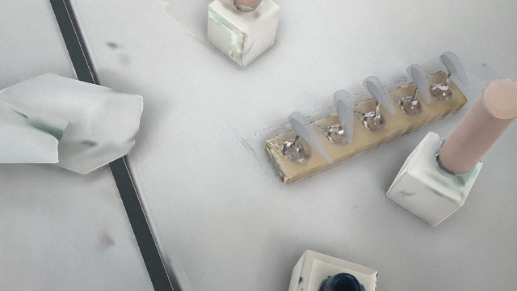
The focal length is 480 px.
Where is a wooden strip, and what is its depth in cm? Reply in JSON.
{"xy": [409, 100], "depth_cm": 24.7}
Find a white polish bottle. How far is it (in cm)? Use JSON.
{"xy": [242, 31], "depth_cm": 23.9}
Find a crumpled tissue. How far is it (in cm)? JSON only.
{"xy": [74, 121], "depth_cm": 20.8}
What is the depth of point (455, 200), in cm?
20.6
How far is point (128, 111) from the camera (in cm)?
21.8
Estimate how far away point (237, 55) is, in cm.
25.6
